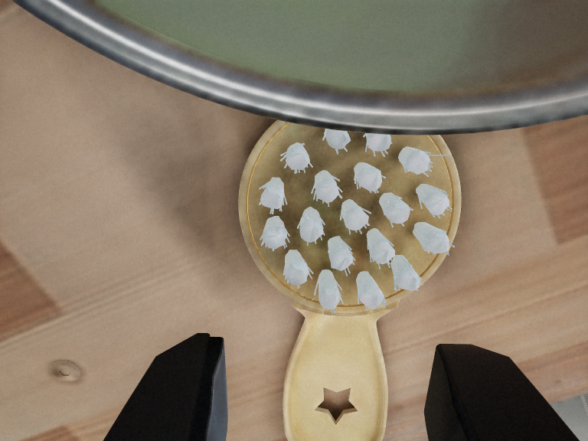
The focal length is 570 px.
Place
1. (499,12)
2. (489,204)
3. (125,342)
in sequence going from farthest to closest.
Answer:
(125,342)
(489,204)
(499,12)

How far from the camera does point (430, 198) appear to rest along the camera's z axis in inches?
3.37

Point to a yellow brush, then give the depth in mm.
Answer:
(326, 240), 101 mm

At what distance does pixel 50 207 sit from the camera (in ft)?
0.39

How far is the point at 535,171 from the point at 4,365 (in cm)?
13.1

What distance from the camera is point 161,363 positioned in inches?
3.73

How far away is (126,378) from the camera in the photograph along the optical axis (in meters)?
0.14

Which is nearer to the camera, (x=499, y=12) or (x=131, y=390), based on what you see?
(x=499, y=12)

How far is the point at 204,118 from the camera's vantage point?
10.7cm

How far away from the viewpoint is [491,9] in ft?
0.22

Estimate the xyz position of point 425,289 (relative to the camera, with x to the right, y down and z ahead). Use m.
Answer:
(0.029, 0.015, 0.127)

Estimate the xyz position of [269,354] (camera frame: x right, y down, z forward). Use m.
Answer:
(-0.006, 0.032, 0.138)

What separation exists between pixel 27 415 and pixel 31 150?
0.258 feet

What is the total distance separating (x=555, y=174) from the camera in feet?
0.37

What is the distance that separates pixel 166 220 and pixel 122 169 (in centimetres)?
1.4

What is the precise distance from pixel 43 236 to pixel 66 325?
25 millimetres

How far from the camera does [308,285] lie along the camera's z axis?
102 mm

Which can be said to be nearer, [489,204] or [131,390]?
[489,204]
